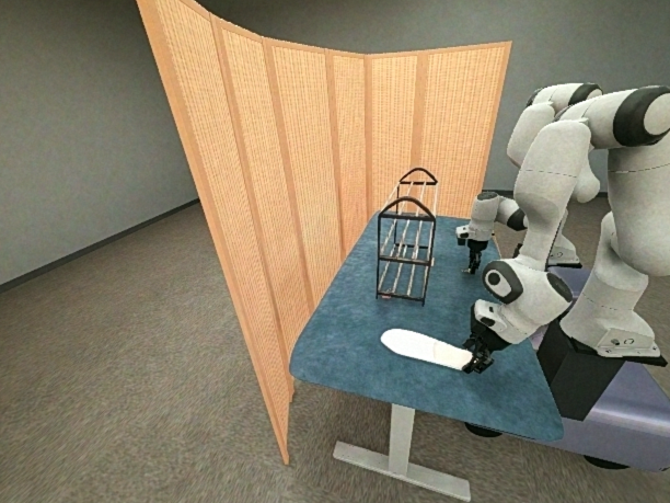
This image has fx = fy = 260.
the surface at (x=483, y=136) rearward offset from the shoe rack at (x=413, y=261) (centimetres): 87
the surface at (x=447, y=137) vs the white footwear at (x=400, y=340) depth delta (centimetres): 99
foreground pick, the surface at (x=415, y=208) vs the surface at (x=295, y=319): surface at (x=295, y=319)
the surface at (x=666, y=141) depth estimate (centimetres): 53
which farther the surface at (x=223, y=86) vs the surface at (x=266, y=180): surface at (x=266, y=180)
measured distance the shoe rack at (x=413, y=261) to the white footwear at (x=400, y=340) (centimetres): 27
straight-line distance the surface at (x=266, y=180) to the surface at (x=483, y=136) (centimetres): 153
